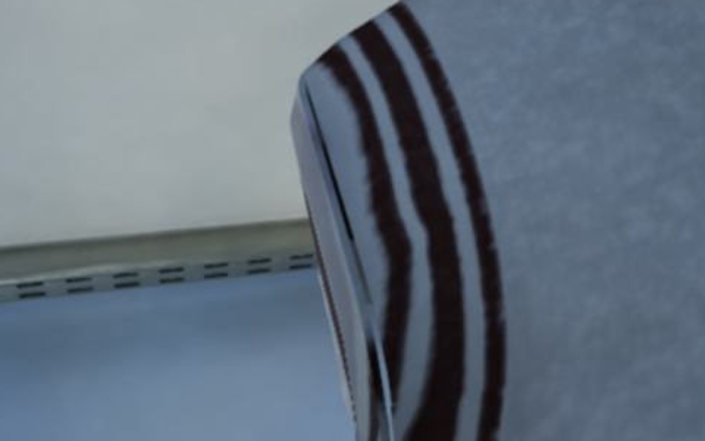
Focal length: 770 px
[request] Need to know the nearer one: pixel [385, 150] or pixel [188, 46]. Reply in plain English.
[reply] Measured from the camera, the closer of pixel [385, 150] and pixel [188, 46] is pixel [385, 150].
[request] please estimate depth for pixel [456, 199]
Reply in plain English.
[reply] Looking through the camera, pixel [456, 199] is about 128 millimetres away.
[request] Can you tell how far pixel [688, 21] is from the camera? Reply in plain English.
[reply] The distance between the camera and pixel [688, 21] comes out to 131 millimetres.
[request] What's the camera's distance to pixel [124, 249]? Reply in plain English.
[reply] Pixel [124, 249] sits 541 millimetres from the camera.
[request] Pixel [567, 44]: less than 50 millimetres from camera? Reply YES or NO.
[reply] NO
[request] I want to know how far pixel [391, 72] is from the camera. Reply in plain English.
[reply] Measured from the camera, pixel [391, 72] is 145 millimetres away.
